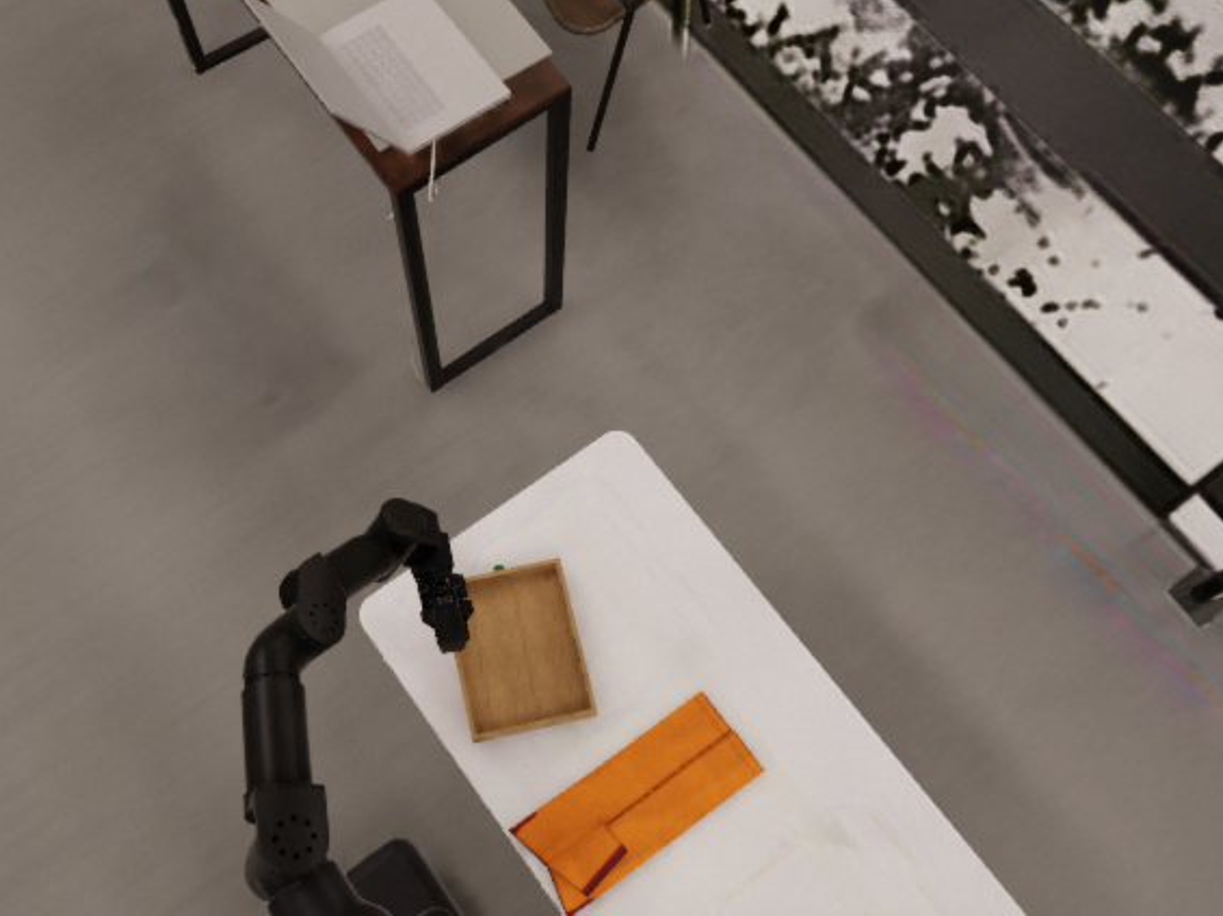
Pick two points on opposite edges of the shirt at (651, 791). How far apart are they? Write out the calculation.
Physical size ≈ 38.5 cm
Edge pixels: (547, 867), (735, 731)
Size in the image = √((735 - 547)² + (867 - 731)²) = 232 px
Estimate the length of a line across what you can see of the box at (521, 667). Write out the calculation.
Physical size ≈ 28.7 cm
Edge pixels: (499, 565), (535, 729)
Size in the image = √((535 - 499)² + (729 - 565)²) = 168 px
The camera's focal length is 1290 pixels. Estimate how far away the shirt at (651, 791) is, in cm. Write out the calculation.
Distance = focal length · physical size / size in the image = 1290 · 38.5 / 232 = 214.1 cm
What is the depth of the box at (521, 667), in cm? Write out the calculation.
Distance = focal length · physical size / size in the image = 1290 · 28.7 / 168 = 220.4 cm
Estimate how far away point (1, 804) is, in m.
2.910
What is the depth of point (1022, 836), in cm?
280.8
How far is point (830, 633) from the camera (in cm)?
298.1
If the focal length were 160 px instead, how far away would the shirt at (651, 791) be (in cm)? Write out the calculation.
Distance = focal length · physical size / size in the image = 160 · 38.5 / 232 = 26.6 cm
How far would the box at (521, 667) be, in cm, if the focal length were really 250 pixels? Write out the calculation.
Distance = focal length · physical size / size in the image = 250 · 28.7 / 168 = 42.7 cm
